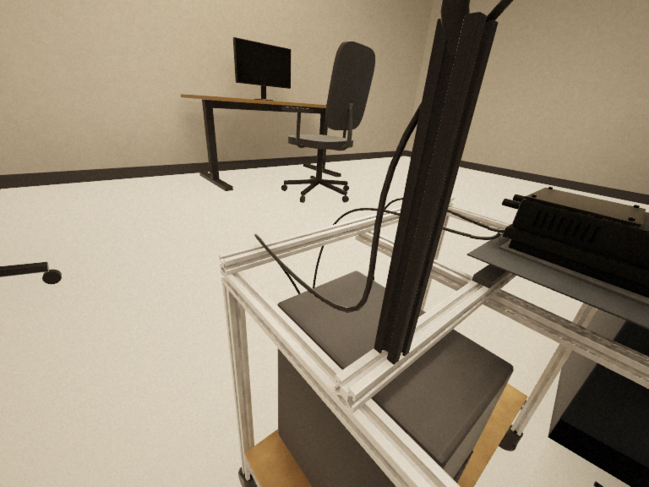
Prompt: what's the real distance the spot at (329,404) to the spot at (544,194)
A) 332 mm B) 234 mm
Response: A

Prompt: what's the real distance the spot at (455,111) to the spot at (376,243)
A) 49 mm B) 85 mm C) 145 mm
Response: B

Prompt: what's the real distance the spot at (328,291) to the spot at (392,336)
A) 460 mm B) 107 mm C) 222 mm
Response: C

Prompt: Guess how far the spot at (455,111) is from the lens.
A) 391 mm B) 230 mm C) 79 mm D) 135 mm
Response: D

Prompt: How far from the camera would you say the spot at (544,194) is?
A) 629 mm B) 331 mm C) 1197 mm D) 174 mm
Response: B

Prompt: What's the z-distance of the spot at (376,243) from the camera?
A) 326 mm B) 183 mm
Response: B

